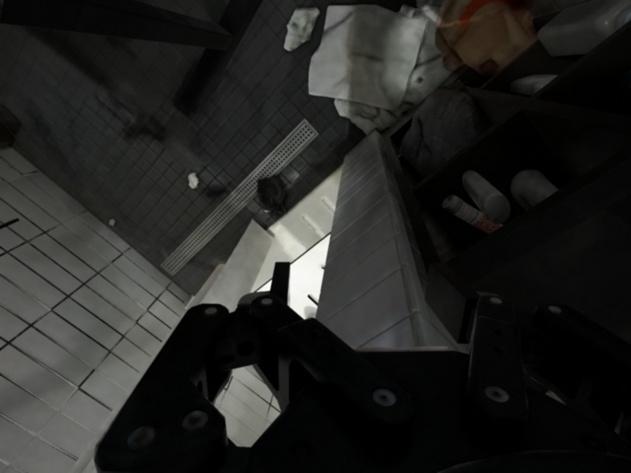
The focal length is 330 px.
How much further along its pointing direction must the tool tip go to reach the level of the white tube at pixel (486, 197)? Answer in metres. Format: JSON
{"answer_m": 0.256}
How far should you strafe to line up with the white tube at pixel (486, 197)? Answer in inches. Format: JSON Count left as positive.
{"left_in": -8.5}
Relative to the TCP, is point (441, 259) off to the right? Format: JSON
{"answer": true}
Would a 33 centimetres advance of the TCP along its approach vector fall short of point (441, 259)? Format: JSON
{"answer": false}
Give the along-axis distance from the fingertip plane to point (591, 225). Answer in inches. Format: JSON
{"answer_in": 3.2}
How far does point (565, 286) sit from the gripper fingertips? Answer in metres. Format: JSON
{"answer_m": 0.228}
